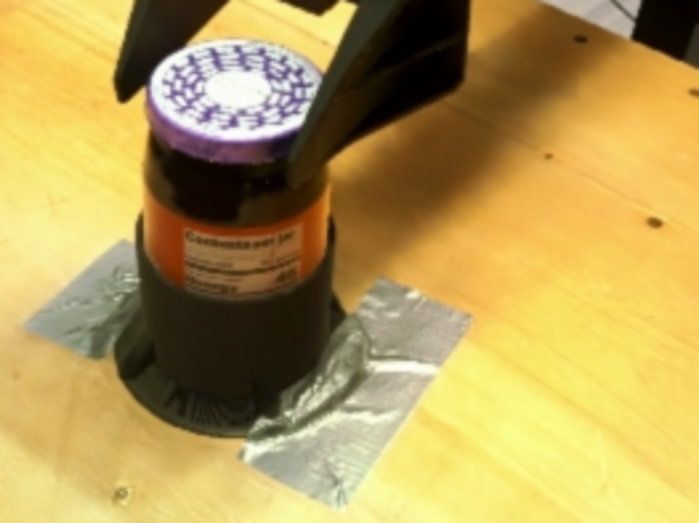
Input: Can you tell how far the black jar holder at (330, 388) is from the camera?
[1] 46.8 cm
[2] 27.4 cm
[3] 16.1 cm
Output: 1
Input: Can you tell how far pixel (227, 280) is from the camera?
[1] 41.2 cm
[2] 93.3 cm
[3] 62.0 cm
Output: 1
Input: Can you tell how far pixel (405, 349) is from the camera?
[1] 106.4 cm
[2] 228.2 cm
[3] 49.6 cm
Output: 3
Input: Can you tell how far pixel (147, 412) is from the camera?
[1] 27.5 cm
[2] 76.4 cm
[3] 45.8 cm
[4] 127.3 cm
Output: 3
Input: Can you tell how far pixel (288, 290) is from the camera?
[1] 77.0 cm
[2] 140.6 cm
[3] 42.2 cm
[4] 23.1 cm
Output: 3
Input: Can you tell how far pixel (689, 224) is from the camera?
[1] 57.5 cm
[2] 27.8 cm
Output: 1
